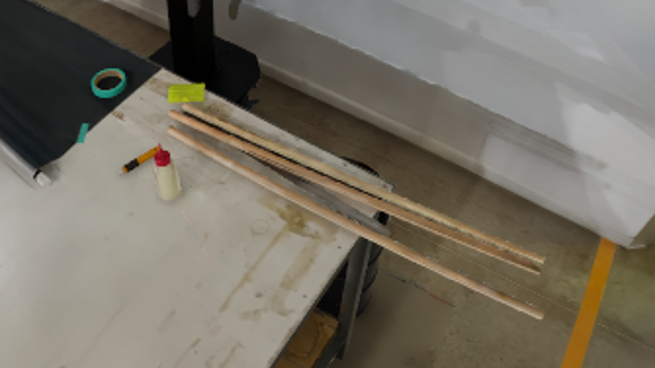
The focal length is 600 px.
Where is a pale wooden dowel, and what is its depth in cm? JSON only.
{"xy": [317, 165], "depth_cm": 135.4}
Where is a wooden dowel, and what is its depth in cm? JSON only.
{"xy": [393, 210], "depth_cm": 131.8}
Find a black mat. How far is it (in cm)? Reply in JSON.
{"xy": [28, 104], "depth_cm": 132.0}
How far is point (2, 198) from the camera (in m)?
1.145
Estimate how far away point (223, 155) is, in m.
1.319
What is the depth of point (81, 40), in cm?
149.6
